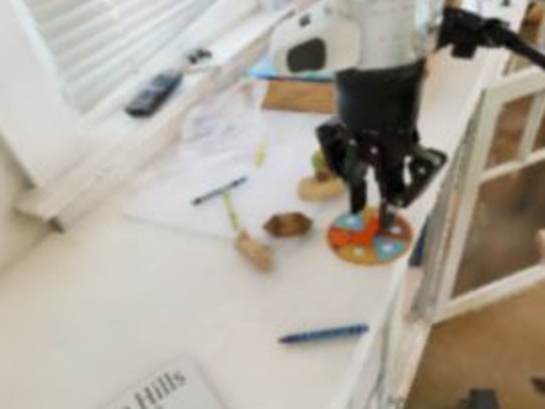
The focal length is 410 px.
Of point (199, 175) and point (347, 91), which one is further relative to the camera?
point (199, 175)

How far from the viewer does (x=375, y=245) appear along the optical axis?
18.23 inches

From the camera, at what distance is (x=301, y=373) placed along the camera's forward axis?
352 millimetres

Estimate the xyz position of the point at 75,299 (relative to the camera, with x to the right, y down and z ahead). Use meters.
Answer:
(-0.242, 0.122, 0.466)

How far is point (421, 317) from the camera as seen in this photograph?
4.873ft

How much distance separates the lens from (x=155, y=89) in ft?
2.260

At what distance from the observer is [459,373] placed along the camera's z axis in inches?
55.17

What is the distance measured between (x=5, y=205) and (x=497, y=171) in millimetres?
1101

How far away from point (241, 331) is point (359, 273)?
14.2 centimetres

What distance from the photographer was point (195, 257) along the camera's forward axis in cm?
49.4

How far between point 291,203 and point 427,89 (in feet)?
1.172

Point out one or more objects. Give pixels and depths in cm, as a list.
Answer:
- clear plastic bag [219, 121]: 65.4 cm

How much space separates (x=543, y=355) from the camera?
4.657 feet

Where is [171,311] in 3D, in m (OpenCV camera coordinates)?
(-0.115, 0.125, 0.430)

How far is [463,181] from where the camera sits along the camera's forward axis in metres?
1.075

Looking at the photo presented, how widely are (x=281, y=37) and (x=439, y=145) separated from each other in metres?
0.348
